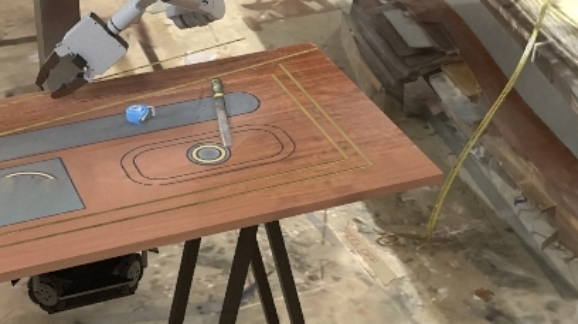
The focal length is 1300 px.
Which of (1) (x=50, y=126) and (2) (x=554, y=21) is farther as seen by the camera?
(2) (x=554, y=21)

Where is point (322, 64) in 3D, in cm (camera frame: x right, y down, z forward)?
(10.4, -30.6, 407.1)

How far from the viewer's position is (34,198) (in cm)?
340.4

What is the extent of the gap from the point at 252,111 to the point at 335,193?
49.3 cm

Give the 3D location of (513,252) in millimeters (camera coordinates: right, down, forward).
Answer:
(822, 332, 4789)

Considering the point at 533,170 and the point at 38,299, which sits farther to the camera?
the point at 533,170

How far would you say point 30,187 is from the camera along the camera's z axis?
3450 mm

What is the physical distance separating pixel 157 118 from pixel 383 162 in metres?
0.681

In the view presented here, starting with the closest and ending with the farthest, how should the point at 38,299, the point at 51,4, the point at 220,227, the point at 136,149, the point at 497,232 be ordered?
the point at 220,227, the point at 136,149, the point at 51,4, the point at 38,299, the point at 497,232

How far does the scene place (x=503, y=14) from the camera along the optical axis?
4774mm

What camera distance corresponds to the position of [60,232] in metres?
3.271

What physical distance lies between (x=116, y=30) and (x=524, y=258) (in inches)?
73.57

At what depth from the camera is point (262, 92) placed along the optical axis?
3.910 metres

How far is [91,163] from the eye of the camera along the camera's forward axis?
3.557 m

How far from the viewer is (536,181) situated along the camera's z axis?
4888 millimetres

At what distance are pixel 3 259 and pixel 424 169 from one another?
115.6cm

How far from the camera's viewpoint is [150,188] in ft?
11.323
